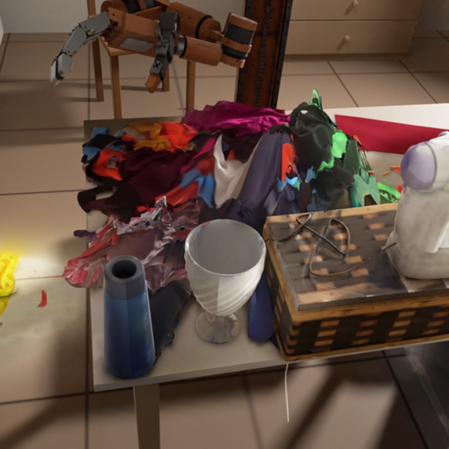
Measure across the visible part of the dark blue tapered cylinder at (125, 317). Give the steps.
True span ≈ 6.0 cm
Edge pixels: (103, 318), (150, 317)
Apparent span = sqrt((150 - 103)^2 + (318 - 317)^2) = 47 px
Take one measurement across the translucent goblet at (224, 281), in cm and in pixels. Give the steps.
True span ≈ 9.1 cm
Edge pixels: (188, 279), (257, 284)
Apparent span = sqrt((257 - 188)^2 + (284 - 279)^2) = 69 px
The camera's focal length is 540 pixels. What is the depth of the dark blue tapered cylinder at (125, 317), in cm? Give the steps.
Distance = focal length * true span / apparent span = 540 * 6.0 / 47 = 68.9 cm
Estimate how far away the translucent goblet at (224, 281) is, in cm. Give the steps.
Distance = focal length * true span / apparent span = 540 * 9.1 / 69 = 71.2 cm
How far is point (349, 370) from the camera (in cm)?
174.4
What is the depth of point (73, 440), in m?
1.515
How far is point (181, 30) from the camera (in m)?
1.327
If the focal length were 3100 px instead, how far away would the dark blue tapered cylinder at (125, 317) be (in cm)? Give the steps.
Distance = focal length * true span / apparent span = 3100 * 6.0 / 47 = 395.7 cm
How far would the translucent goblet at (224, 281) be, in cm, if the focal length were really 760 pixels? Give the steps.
Distance = focal length * true span / apparent span = 760 * 9.1 / 69 = 100.2 cm
